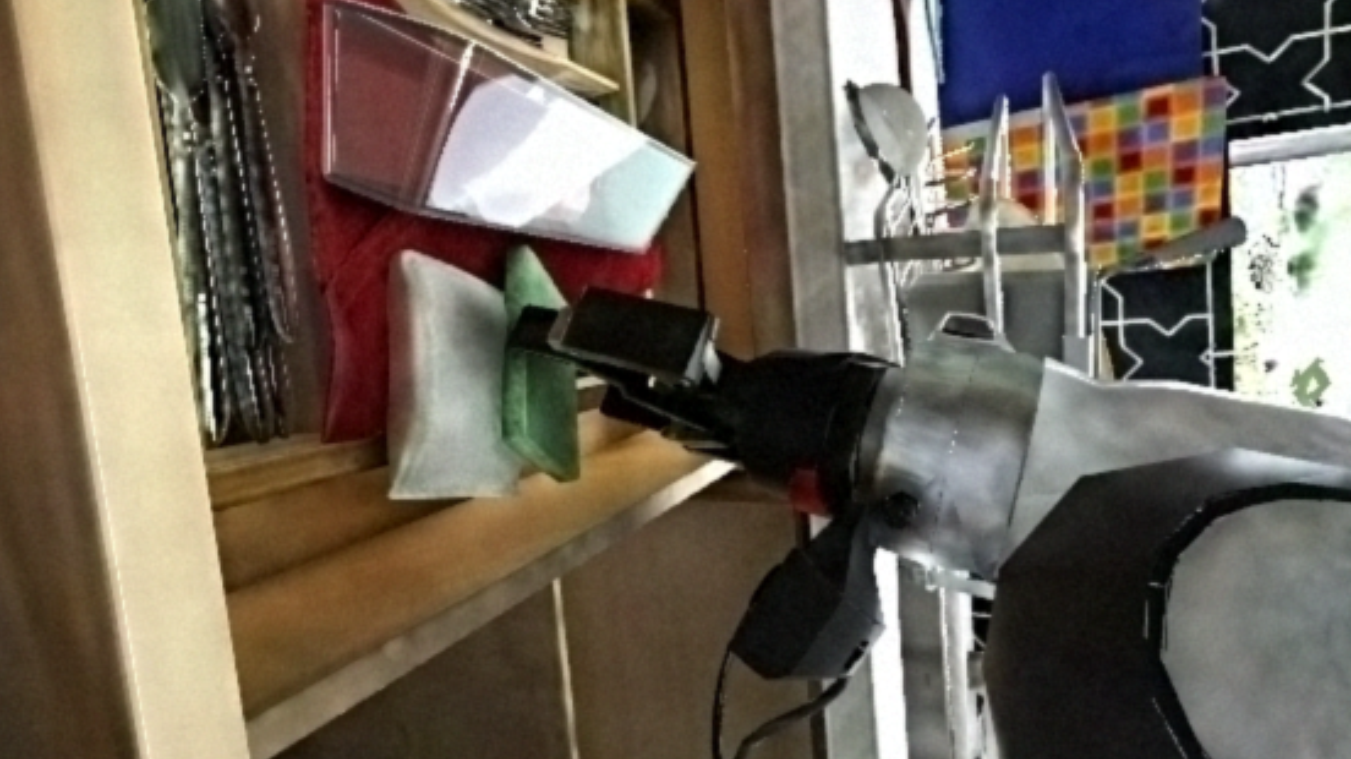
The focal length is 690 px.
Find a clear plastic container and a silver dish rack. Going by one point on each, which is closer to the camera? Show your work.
Clear plastic container: at (414, 91), depth ≈ 23.1 cm
Silver dish rack: at (901, 248), depth ≈ 39.9 cm
Compare the depths: 23.1 < 39.9
Closer: clear plastic container
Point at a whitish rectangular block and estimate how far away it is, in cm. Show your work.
Pixel: (454, 419)
Edges: (454, 266), (454, 496)
Apparent size = 496 − 266 = 230 px
Real size ≈ 10.1 cm
Depth = focal length × real size / apparent size = 690 × 10.1 / 230 = 30.3 cm
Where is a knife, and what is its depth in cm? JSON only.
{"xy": [170, 15], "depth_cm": 24.6}
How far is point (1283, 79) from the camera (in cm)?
82.1
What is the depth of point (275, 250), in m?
0.270
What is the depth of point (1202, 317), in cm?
88.0
